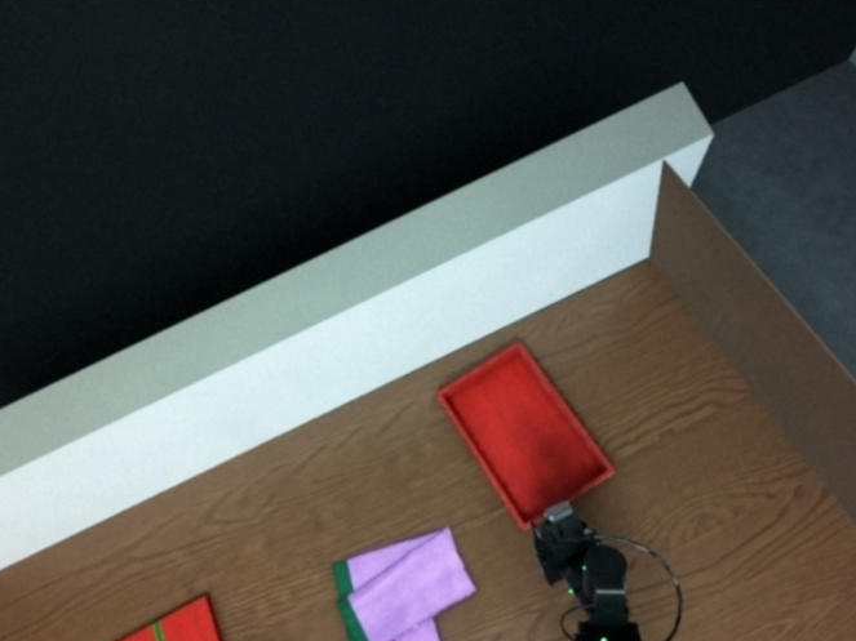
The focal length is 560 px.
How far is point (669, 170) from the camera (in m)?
0.888
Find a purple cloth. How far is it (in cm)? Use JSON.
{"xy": [422, 569], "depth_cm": 105.9}
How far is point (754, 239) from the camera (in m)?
1.974
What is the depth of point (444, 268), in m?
0.898
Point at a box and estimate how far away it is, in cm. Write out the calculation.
Pixel: (526, 453)
Edges: (479, 462), (566, 406)
Size in pixels = √((566 - 479)² + (462 - 406)²) = 103 px
True size ≈ 20.4 cm
Distance from the camera = focal length × true size / size in pixels = 560 × 20.4 / 103 = 110.9 cm
